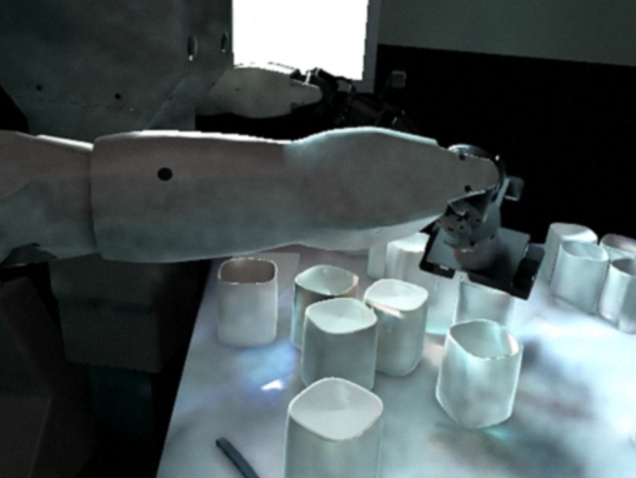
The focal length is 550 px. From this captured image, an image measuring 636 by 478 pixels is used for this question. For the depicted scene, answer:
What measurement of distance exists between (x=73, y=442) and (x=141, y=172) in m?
0.81

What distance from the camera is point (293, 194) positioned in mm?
441

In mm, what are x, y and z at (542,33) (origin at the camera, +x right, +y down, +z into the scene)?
(759, -695, 1767)

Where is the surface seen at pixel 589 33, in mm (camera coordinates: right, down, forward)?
(926, -705, 1772)

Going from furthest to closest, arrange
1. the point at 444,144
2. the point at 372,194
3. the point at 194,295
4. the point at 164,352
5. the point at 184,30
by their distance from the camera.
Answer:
the point at 444,144
the point at 194,295
the point at 164,352
the point at 184,30
the point at 372,194

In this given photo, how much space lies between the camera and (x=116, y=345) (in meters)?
0.90

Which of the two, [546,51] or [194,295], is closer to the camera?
[194,295]

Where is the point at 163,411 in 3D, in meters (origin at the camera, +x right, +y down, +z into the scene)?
(-0.260, 0.292, 0.984)

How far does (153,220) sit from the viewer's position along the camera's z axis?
16.38 inches

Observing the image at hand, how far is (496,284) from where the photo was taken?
1.987 ft

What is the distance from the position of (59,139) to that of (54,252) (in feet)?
0.27

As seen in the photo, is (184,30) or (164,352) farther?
(164,352)

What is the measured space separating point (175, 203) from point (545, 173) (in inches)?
72.17

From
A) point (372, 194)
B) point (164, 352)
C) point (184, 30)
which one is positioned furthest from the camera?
point (164, 352)

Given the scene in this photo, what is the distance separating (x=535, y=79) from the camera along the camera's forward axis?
1827mm

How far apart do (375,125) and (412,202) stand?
546mm

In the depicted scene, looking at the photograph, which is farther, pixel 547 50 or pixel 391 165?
pixel 547 50

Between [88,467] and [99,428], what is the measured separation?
0.393 ft

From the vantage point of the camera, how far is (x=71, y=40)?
716 millimetres

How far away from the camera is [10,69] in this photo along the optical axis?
747 millimetres

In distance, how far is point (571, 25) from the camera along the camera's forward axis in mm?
1760

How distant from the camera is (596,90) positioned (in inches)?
72.88

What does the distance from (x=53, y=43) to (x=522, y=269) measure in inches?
25.04
